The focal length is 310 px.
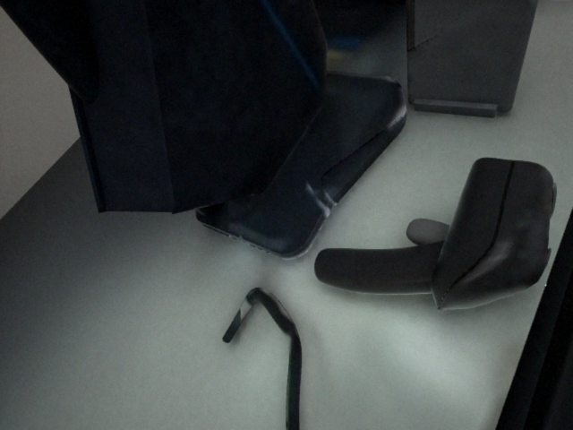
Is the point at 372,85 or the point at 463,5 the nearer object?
the point at 463,5

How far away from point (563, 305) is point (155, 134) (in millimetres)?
293

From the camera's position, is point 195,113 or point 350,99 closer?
point 195,113

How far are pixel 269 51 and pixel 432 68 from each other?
5.35 inches

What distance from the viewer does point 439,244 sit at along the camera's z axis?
179mm

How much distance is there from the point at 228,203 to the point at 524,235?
0.225 metres

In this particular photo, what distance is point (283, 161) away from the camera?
26.2 cm

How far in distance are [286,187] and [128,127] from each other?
0.135 meters

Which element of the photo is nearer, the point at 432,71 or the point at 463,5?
the point at 463,5

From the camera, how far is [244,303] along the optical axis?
24.5cm

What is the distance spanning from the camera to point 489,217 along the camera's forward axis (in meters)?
0.150

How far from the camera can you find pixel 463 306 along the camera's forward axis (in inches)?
6.67

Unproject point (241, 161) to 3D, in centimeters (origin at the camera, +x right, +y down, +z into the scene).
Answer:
(-3.2, -3.8, 22.1)

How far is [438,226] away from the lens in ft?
0.618

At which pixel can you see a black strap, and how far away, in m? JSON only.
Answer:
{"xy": [265, 298], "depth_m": 0.241}

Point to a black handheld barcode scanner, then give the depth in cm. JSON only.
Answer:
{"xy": [475, 268], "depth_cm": 15.0}

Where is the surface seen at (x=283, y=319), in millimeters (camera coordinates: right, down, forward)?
(-2, 77, 227)

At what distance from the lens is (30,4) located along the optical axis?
15.2 cm

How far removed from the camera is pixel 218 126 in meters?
0.201
